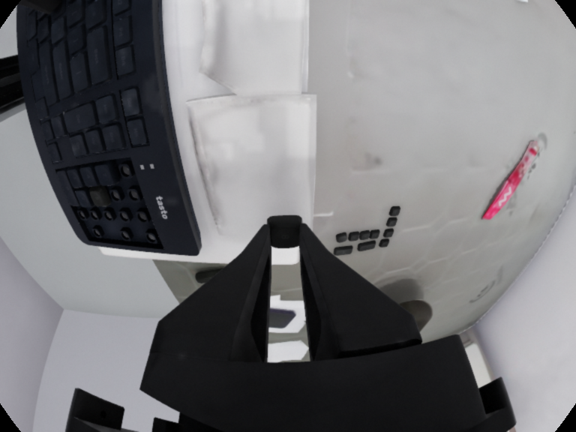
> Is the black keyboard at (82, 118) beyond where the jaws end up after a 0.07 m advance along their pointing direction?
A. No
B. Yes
A. No
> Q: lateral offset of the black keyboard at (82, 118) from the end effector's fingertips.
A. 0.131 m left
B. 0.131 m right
A. 0.131 m left
